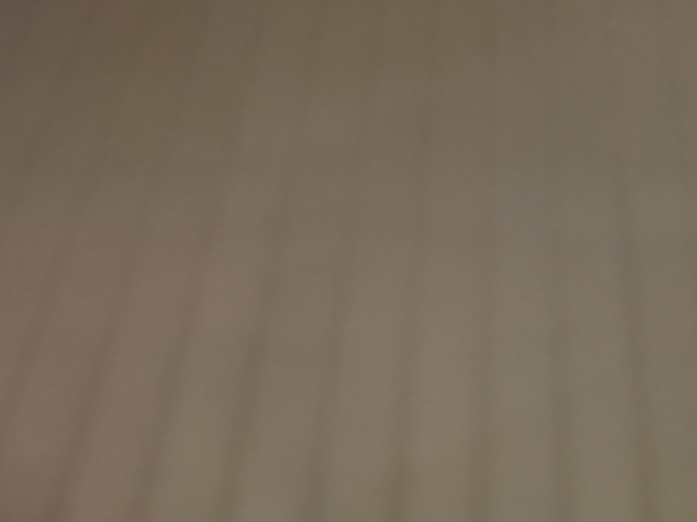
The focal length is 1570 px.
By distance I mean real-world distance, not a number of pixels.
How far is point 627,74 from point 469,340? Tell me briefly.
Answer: Roughly 4.8 centimeters in a straight line.
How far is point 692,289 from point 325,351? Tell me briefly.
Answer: Roughly 3.5 centimeters in a straight line.
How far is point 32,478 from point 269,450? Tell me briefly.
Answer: Roughly 1.9 centimeters in a straight line.
